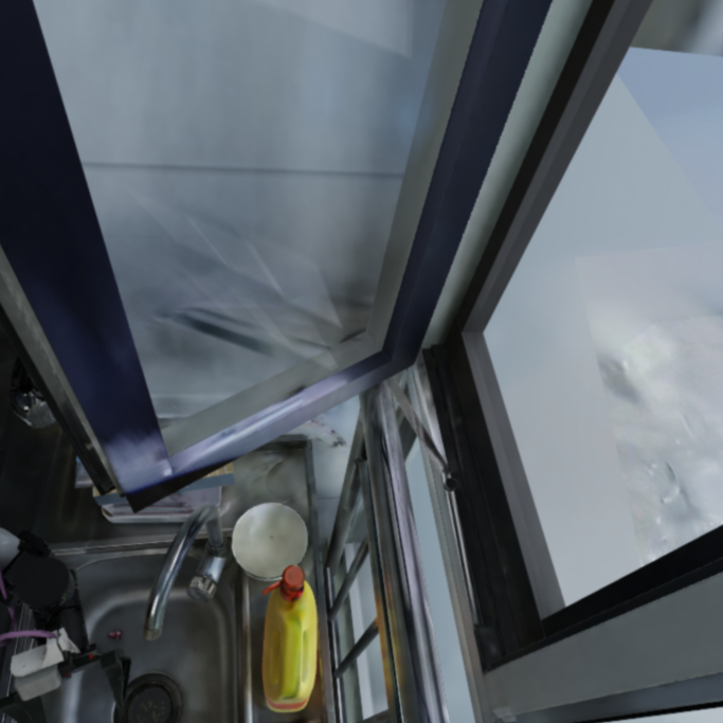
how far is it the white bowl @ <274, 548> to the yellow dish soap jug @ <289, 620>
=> 0.26 m
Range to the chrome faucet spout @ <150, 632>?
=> 0.69 m
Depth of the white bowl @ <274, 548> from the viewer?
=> 0.98 m
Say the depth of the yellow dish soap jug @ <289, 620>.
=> 0.73 m
